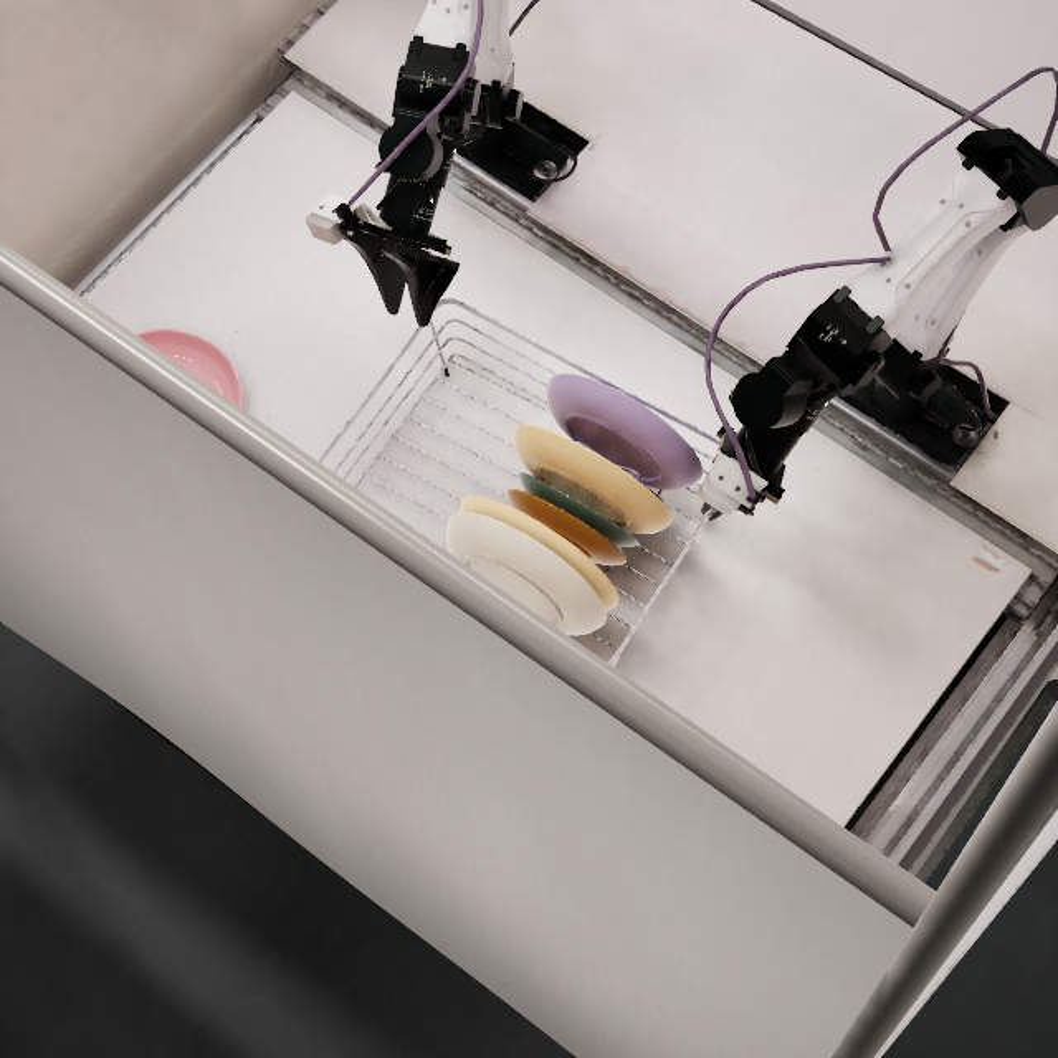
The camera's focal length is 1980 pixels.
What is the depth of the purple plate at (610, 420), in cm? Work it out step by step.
Actual size ≈ 19.4 cm
Opposite edges: (547, 384), (699, 479)
Apparent size = √((699 - 547)² + (479 - 384)²) = 179 px
Distance = focal length × actual size / apparent size = 1980 × 19.4 / 179 = 214.6 cm
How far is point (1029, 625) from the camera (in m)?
2.234
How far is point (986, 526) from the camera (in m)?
2.252
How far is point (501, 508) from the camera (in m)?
2.036
